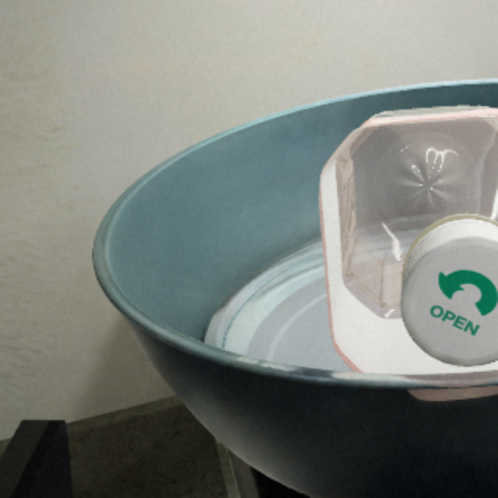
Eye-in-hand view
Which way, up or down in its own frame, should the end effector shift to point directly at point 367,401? Go down.
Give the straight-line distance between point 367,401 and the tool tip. Around 0.089 meters, I'd say.
